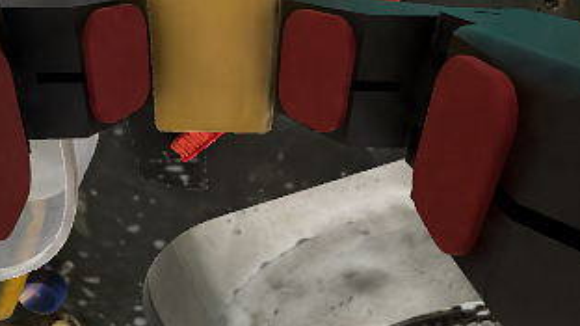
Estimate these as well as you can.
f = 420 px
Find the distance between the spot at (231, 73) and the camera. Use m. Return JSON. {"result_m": 0.156}
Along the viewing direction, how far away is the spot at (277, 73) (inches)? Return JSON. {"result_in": 5.8}
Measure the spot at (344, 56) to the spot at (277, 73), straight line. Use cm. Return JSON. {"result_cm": 3.5}
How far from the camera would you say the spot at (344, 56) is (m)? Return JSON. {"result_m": 0.120}
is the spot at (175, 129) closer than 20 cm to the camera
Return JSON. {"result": true}
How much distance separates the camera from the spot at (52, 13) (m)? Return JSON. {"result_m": 0.101}
